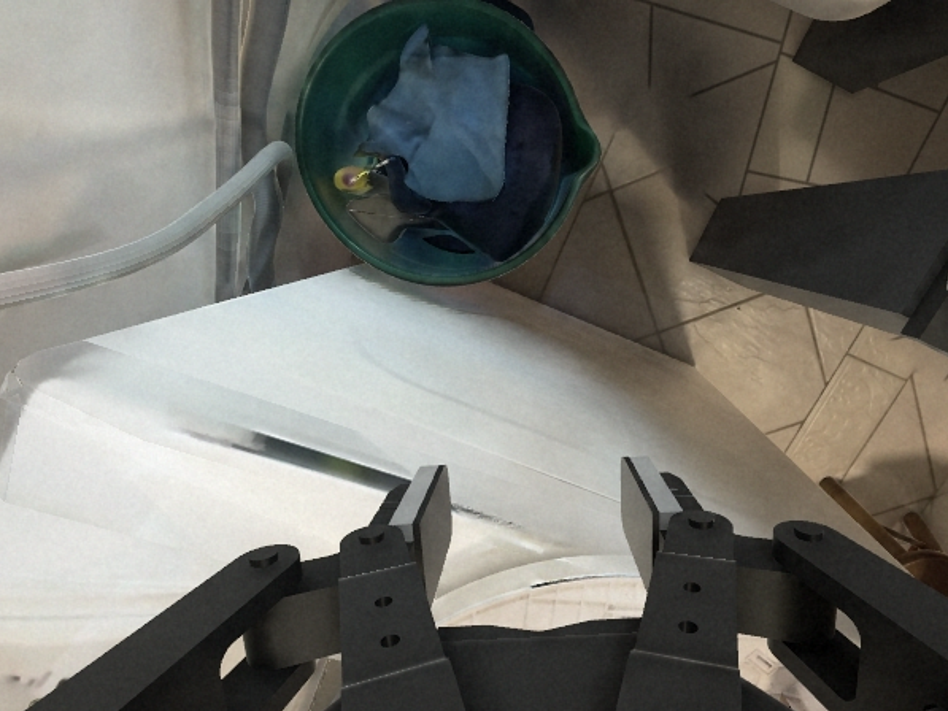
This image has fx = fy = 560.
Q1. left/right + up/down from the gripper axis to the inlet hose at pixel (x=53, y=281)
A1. 255 mm to the left, then 51 mm up

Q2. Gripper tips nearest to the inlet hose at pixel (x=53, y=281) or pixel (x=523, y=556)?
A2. pixel (x=523, y=556)

